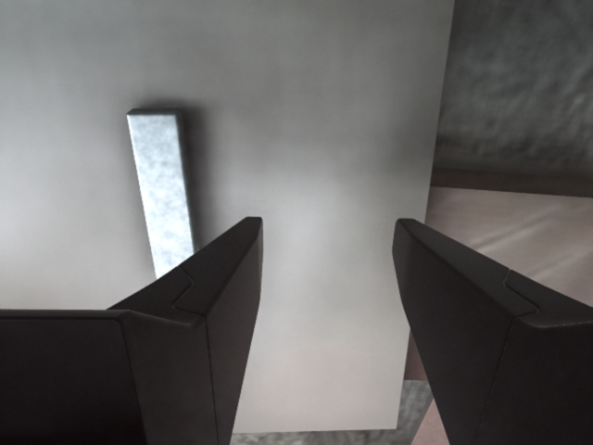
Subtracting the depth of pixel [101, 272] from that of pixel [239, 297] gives -0.063 meters.
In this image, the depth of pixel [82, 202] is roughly 0.134 meters.
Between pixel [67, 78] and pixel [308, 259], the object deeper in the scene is pixel [308, 259].
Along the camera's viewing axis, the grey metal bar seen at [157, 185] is 0.126 meters out.
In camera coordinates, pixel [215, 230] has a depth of 0.139 meters.
